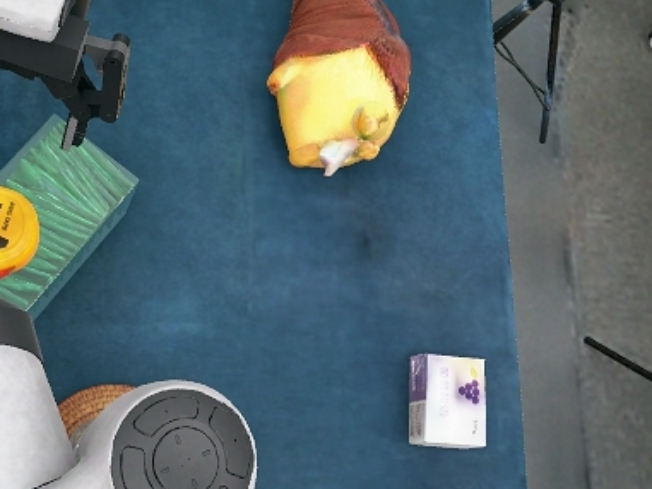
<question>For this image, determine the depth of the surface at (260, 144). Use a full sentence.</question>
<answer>The estimated depth of the surface at (260, 144) from the camera is 939 mm.</answer>
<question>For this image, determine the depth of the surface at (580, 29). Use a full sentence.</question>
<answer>The estimated depth of the surface at (580, 29) from the camera is 2046 mm.</answer>
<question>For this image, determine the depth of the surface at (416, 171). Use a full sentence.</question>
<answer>The estimated depth of the surface at (416, 171) from the camera is 988 mm.</answer>
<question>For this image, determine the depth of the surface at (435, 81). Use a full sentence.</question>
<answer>The estimated depth of the surface at (435, 81) from the camera is 1026 mm.</answer>
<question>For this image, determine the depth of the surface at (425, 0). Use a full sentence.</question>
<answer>The estimated depth of the surface at (425, 0) from the camera is 1050 mm.</answer>
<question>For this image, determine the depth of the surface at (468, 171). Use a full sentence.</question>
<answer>The estimated depth of the surface at (468, 171) from the camera is 1008 mm.</answer>
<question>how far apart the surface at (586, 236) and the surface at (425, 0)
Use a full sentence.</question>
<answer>The vector from the surface at (586, 236) to the surface at (425, 0) has a length of 992 mm.</answer>
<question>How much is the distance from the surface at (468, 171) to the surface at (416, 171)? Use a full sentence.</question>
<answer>The surface at (416, 171) lies at a distance from the surface at (468, 171) of about 62 mm.</answer>
